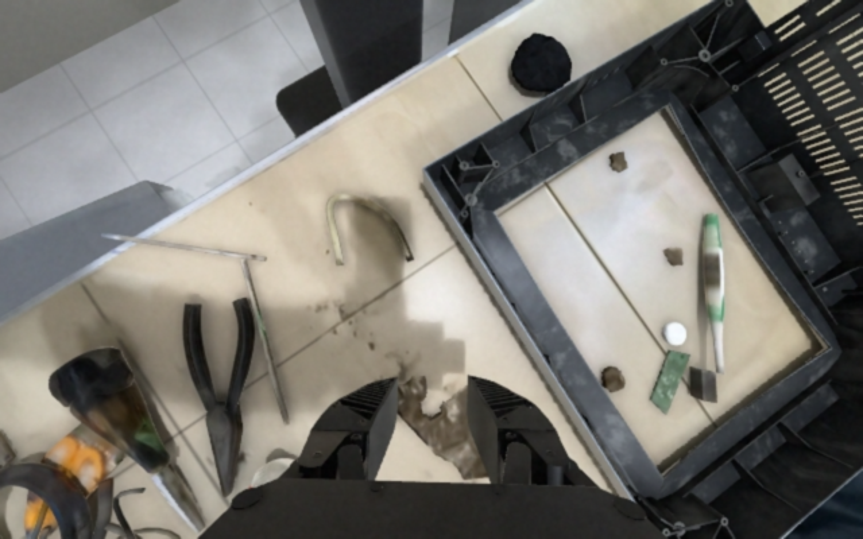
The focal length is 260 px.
Find the offset of the thin metal rod at [271, 360] from the fingertip point, expressed in the gripper frame. (Unit: centimeters)
left 13.8, up 0.4, forward 6.6

sideways + vertical offset from gripper axis to the beige tube
(Unit: centimeters)
left 3.6, up 12.7

How far apart sideways are the gripper tips and the black needle nose pliers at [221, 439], and in what direction in centimeters?
left 17.3

